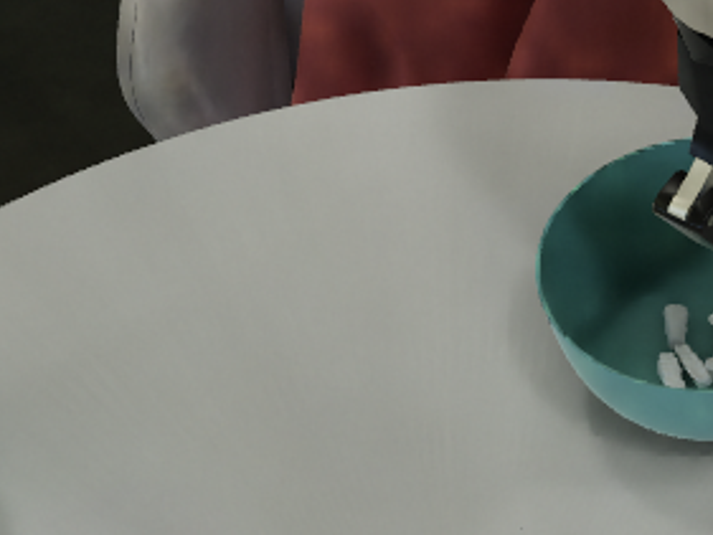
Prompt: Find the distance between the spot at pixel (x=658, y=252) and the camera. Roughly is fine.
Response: 5 feet.

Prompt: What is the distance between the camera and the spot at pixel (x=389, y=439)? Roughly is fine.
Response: 5 feet.

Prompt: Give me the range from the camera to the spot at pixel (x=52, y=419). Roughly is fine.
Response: 5 feet.

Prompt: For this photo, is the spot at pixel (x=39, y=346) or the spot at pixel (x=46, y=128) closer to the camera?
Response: The spot at pixel (x=39, y=346).

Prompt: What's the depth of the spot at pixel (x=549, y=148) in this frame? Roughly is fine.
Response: 5 feet.

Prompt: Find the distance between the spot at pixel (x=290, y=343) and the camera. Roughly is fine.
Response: 5 feet.

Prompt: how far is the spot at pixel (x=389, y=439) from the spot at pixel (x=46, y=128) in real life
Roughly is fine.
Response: 4 feet.

